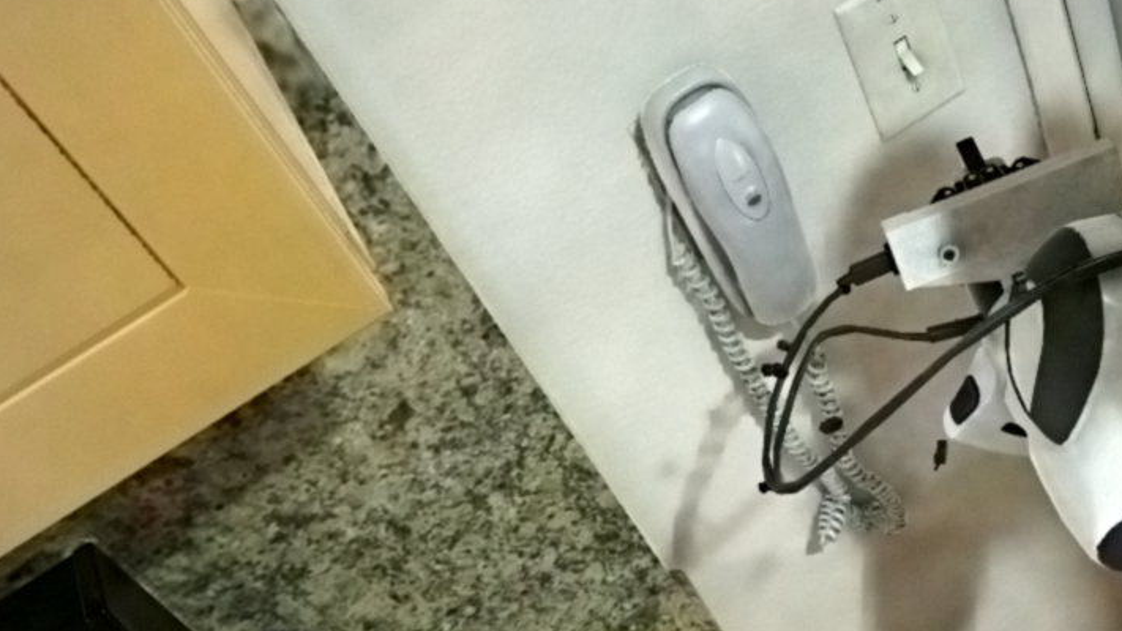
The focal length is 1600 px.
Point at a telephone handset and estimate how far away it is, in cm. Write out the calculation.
Location: (720, 175)
Endpoints: (705, 222), (788, 186)
Size in the image = sqrt((788 - 705)**2 + (222 - 186)**2) = 90 px
Physical size ~ 5.7 cm
Distance from the camera = focal length * physical size / size in the image = 1600 * 5.7 / 90 = 101.3 cm
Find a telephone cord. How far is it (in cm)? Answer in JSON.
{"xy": [837, 518], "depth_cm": 126.8}
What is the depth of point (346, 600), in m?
1.104
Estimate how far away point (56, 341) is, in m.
0.587
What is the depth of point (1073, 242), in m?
0.762
